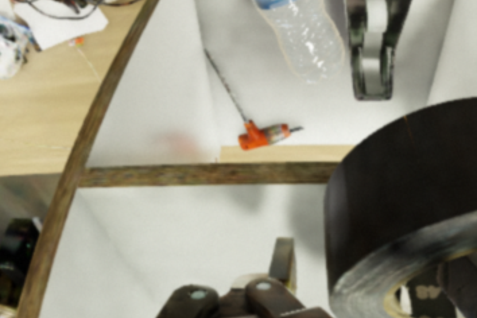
The forward offset of the black tape dispenser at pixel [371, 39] from the gripper's fingertips along the gripper's axis is 27.0 centimeters.
Relative to the end effector, the clear plastic bottle at pixel [289, 3] falls on the left.
The spot at pixel [213, 171] is located 7.7 centimeters from the end effector's fingertips.
In the pointing direction, the distance still to close between the jaws and the clear plastic bottle at pixel [289, 3] is 22.8 centimeters.
